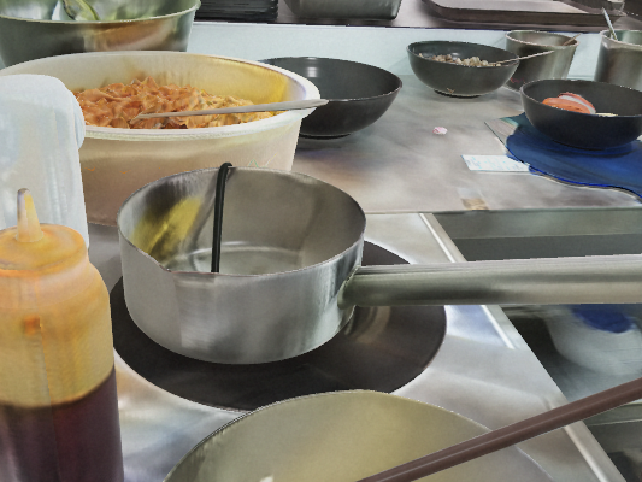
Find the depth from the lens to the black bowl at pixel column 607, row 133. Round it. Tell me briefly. Close to 96 centimeters.
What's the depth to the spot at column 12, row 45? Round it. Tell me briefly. Roughly 96 centimeters.
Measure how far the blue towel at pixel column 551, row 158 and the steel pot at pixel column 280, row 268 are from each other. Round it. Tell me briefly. I get 50 centimeters.
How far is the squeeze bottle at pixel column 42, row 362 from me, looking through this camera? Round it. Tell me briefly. Its depth is about 35 centimeters.
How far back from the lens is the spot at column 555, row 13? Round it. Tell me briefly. 142 centimeters or so.
